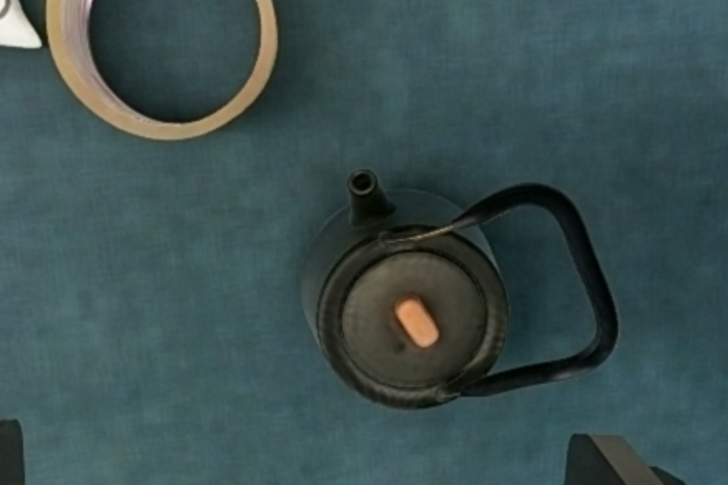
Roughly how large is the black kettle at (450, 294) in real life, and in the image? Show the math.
Actual size: about 13.2 cm
Edge pixels: (301, 283), (616, 307)
Size in pixels = sqrt((616 - 301)^2 + (307 - 283)^2) = 316 px
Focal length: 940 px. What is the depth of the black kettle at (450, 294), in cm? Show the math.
Distance = focal length * actual size / size in pixels = 940 * 13.2 / 316 = 39.3 cm
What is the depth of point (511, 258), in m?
0.445
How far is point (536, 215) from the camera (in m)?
0.440
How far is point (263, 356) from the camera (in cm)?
45.9
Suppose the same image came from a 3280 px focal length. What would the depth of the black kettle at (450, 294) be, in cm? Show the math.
Distance = focal length * actual size / size in pixels = 3280 * 13.2 / 316 = 137.0 cm
